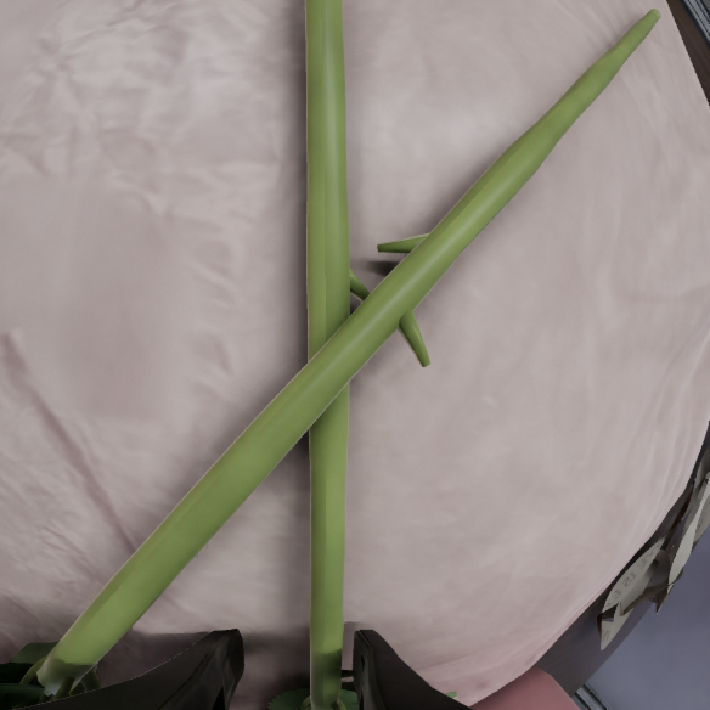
Please check if the fingers are aligned to pixel (601, 370) within 50mm. Answer yes or no.

no

How much up or down, in tool terms, separates the jaws' aim from pixel (531, 570)? Reply in plain English.

Viewed through the wrist-mounted camera, pixel (531, 570) is displaced vertically from the gripper's boresight by 8mm up.

TCP to pixel (652, 281), side/vertical/depth components? Reply in plain English.

The move that takes the tool tip to pixel (652, 281), in its own frame, is 105mm right, 95mm up and 9mm forward.

What forward advance puts the fingertips level with pixel (601, 370)? Reply in plain English.

Only counting the approach direction, pixel (601, 370) is forward of the fingertip plane by 12mm.

